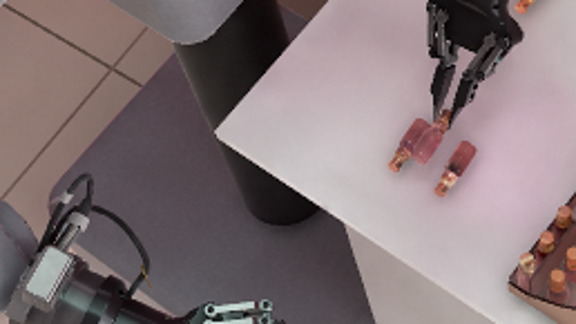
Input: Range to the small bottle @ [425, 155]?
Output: 4.1 feet
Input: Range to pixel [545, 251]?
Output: 3.9 feet
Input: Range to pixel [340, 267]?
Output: 6.0 feet
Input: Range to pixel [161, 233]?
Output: 6.3 feet
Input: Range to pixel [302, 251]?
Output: 6.1 feet
